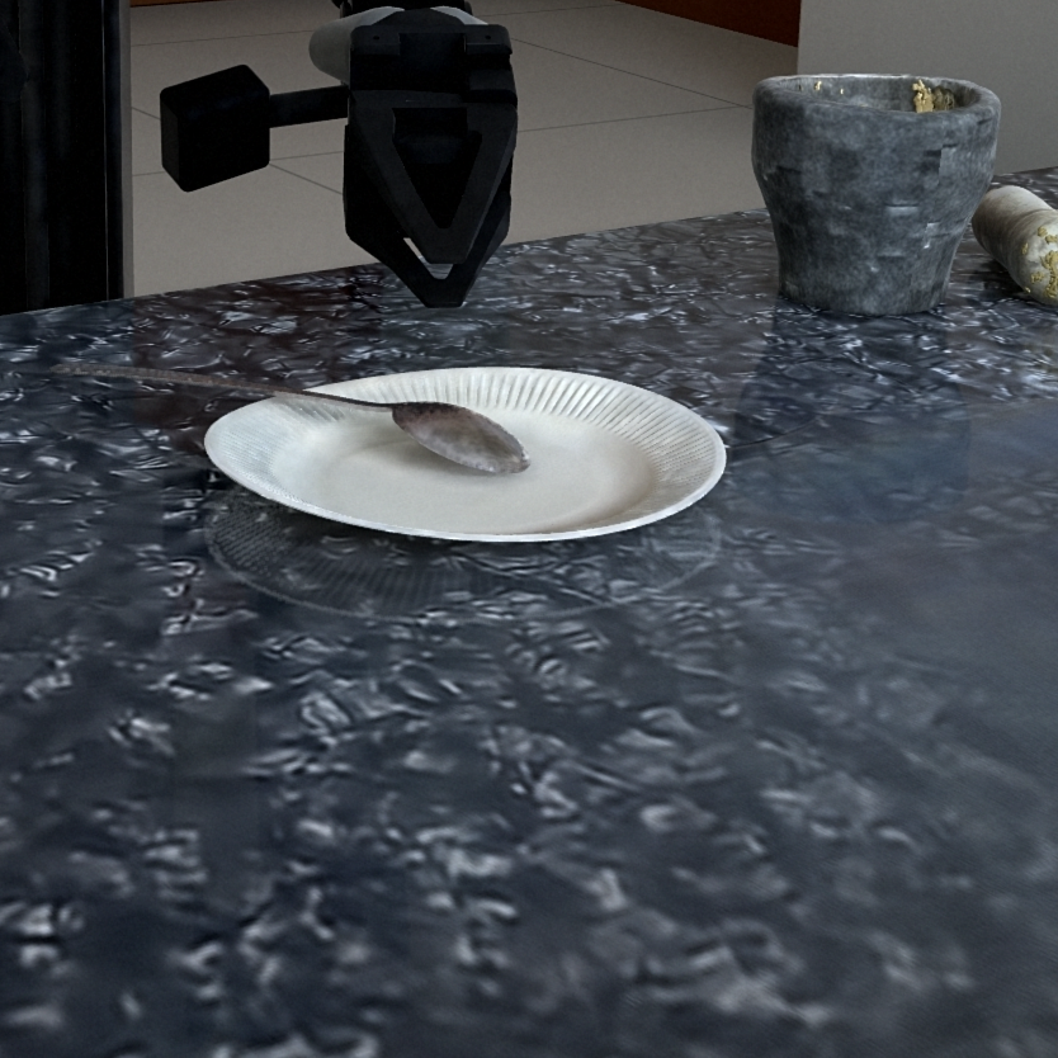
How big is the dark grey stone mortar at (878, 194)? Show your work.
True size ~ 9.8 cm
Endpoints: (761, 194), (985, 194)
Apparent size = 985 - 761 = 224 px
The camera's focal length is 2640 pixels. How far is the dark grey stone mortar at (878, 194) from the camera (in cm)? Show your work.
Distance from the camera = focal length * true size / apparent size = 2640 * 9.8 / 224 = 115.5 cm
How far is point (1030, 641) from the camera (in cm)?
81.8
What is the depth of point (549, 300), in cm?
117.1
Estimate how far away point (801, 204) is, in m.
1.147
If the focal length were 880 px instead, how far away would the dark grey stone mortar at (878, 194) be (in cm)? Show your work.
Distance from the camera = focal length * true size / apparent size = 880 * 9.8 / 224 = 38.5 cm
